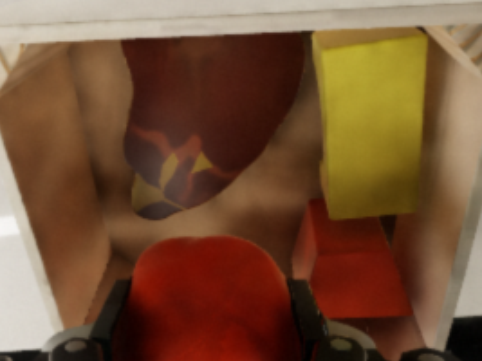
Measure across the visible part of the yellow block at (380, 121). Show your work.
Physical size ≈ 3.0 cm
Endpoints: (323, 124), (422, 120)
Size in pixels = √((422 - 323)² + (124 - 120)²) = 99 px
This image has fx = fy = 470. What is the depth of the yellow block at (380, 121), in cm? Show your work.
Distance = focal length · physical size / size in pixels = 470 · 3.0 / 99 = 14.2 cm
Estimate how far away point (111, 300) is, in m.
0.136
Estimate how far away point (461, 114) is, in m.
0.128
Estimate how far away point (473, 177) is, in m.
0.121
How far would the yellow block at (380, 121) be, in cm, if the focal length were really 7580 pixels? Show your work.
Distance = focal length · physical size / size in pixels = 7580 · 3.0 / 99 = 229.7 cm
